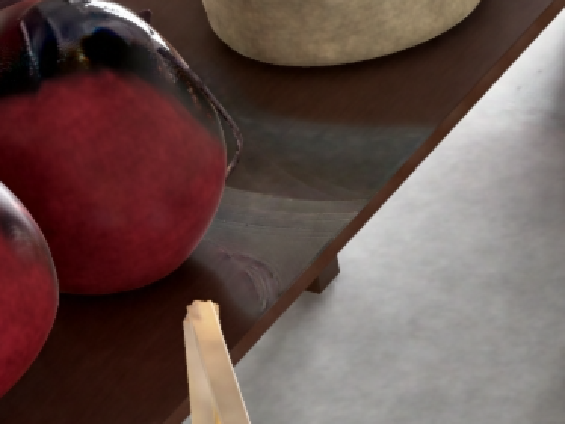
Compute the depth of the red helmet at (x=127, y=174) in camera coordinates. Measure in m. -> 4.23
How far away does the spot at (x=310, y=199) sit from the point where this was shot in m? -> 4.41
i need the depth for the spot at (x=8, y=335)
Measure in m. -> 4.08
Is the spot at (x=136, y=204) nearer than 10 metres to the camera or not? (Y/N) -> Y
